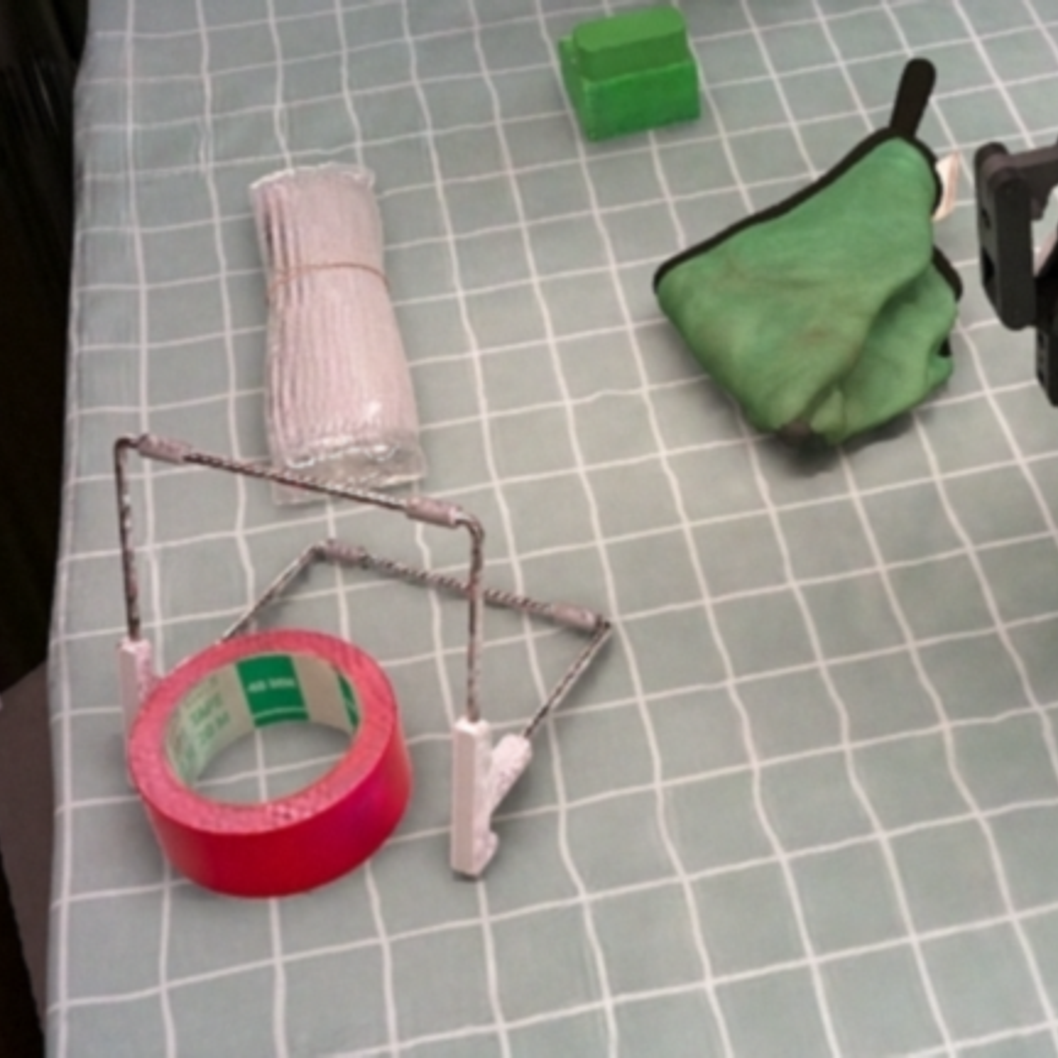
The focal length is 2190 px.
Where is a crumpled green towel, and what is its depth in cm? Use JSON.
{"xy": [782, 336], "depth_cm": 100.0}
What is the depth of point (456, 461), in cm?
101.9
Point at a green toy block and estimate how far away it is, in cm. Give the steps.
Location: (615, 60)
Opposite edges: (617, 15), (643, 131)
Apparent span = sqrt((643 - 617)^2 + (131 - 15)^2) = 119 px
Physical span: about 6.4 cm
Distance from the camera = focal length * physical span / apparent span = 2190 * 6.4 / 119 = 117.8 cm
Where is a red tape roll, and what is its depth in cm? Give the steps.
Location: (175, 740)
Opposite edges: (145, 806), (398, 721)
Apparent span = sqrt((398 - 145)^2 + (806 - 721)^2) = 267 px
Physical span: about 10.0 cm
Distance from the camera = focal length * physical span / apparent span = 2190 * 10.0 / 267 = 82.0 cm
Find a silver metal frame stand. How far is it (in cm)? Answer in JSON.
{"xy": [473, 765], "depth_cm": 81.9}
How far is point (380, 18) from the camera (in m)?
1.29
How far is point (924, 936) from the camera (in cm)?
81.9
